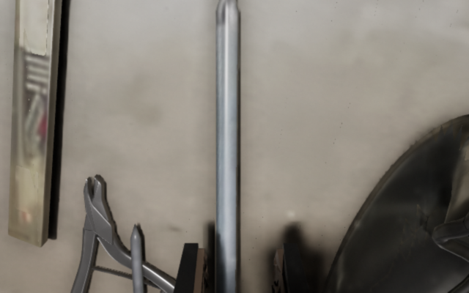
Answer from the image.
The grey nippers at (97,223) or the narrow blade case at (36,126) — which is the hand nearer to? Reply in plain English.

Weighing the grey nippers at (97,223) against the narrow blade case, the one closer to the hand is the grey nippers.

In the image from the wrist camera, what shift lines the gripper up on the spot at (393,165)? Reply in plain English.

The lateral and vertical move bringing the gripper in line with the spot at (393,165) is 55 millimetres to the right and 19 millimetres up.

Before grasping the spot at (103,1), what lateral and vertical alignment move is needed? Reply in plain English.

Relative to where the gripper currently aims, the spot at (103,1) lies 45 millimetres to the left and 72 millimetres up.

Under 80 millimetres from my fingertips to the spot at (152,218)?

Yes.

